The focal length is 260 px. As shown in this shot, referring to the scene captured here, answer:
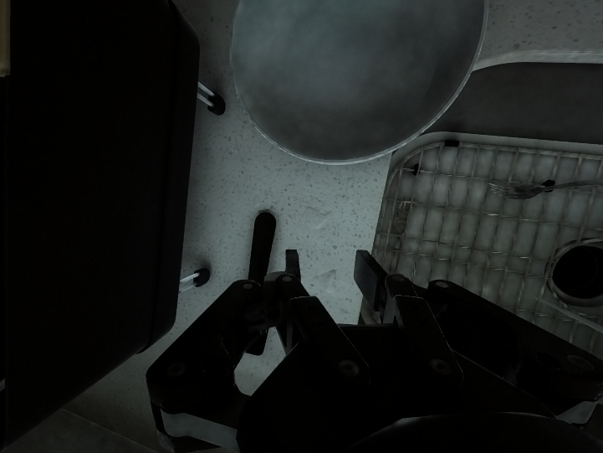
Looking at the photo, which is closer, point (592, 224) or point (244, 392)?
point (244, 392)

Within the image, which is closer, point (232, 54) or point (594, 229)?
point (232, 54)

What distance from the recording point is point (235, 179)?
11.33 inches

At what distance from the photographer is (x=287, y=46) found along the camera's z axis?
250mm

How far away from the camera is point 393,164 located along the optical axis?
462 mm

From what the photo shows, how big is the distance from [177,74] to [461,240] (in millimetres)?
483

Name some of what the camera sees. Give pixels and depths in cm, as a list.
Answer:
- fork (518, 193): 41.6 cm
- black dish drying rack (189, 44): 20.9 cm
- black scoop (268, 221): 28.1 cm
- metal sink grid (416, 169): 44.8 cm

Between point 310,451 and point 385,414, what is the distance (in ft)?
0.07

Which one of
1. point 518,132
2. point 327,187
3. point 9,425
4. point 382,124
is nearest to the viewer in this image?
point 9,425

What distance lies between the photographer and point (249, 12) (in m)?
0.22

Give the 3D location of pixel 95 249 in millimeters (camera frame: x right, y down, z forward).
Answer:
(-128, 14, 153)

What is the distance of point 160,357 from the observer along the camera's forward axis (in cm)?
7.4

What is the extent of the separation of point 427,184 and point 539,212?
0.17m

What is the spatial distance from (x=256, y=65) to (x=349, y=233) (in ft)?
0.60

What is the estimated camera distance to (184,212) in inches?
9.25

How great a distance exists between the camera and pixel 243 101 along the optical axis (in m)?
0.21

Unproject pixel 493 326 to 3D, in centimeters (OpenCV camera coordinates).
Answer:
(7.2, 3.8, 10.2)

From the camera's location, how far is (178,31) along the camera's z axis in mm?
195
